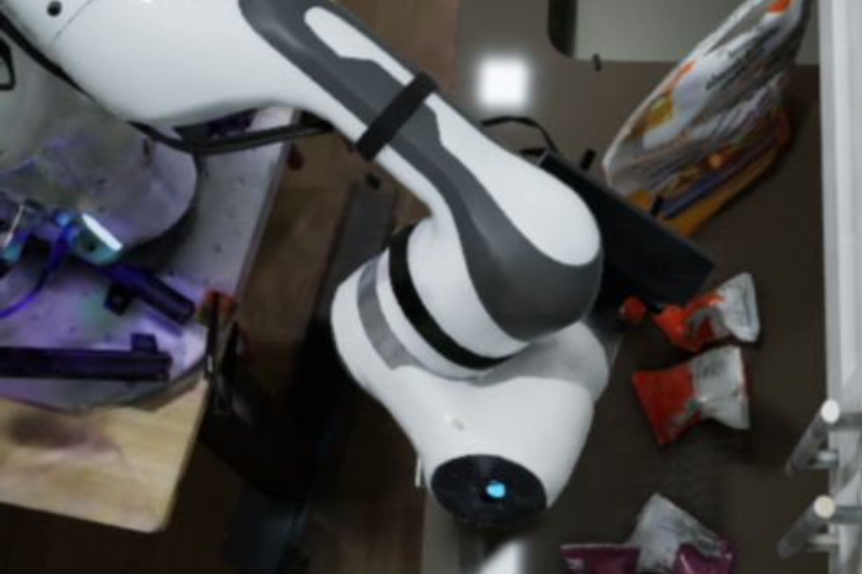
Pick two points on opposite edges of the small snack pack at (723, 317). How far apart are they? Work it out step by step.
True size ≈ 8.9 cm
Endpoints: (671, 340), (756, 303)
Apparent size = sqrt((756 - 671)^2 + (340 - 303)^2) = 93 px
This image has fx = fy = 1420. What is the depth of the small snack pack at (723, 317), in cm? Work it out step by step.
Depth = focal length * true size / apparent size = 1420 * 8.9 / 93 = 135.9 cm
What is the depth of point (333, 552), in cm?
222.1
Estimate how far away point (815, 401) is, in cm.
135.0
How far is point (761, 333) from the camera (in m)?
1.373
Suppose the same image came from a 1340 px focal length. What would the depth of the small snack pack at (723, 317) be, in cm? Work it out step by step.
Depth = focal length * true size / apparent size = 1340 * 8.9 / 93 = 128.2 cm
